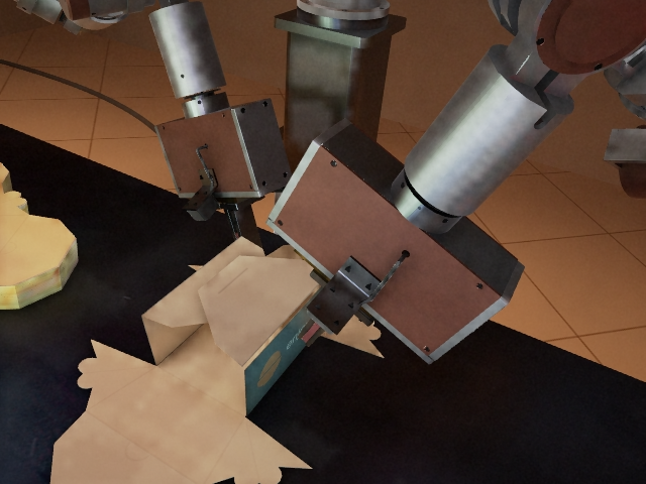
From the camera, the point at <555, 295> is more distant than the point at <131, 366> by 167.6 cm.
From the camera, the point at <469, 453> is more distant than the point at <345, 251> by 8.5 cm.
From the lens, the point at <220, 355> is about 51.1 cm away.
The point at <352, 378> appears at a camera distance of 50.3 cm.
